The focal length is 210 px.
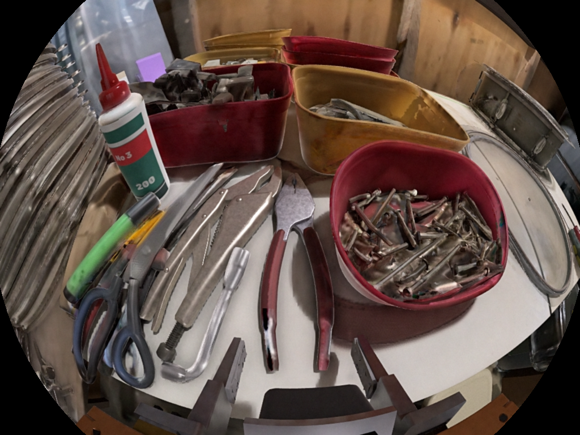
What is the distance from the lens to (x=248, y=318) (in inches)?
5.63

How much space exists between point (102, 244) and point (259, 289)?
0.155 m

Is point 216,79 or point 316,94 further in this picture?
point 316,94

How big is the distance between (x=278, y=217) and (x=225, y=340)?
0.113 metres

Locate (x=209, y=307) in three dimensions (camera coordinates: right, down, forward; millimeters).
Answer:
(-65, 73, 146)

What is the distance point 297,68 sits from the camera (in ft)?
0.760

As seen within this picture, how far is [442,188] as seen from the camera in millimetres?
193

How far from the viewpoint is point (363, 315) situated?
0.469 ft

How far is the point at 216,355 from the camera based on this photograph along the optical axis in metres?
0.125

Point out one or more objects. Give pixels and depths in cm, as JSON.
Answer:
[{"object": "locking pliers", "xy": [247, 197], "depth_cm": 18.8}]

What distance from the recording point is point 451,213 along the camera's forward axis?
0.174 meters

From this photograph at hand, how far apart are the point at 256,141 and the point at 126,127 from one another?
0.133m

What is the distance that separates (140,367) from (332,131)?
267mm

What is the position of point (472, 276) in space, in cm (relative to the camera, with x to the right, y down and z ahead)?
(14.8, 4.8, 11.5)

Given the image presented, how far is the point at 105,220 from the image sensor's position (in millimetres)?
172

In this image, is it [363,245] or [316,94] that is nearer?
[363,245]

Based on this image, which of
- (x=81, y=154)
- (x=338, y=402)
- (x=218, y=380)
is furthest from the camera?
(x=81, y=154)

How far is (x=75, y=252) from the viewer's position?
0.451 feet
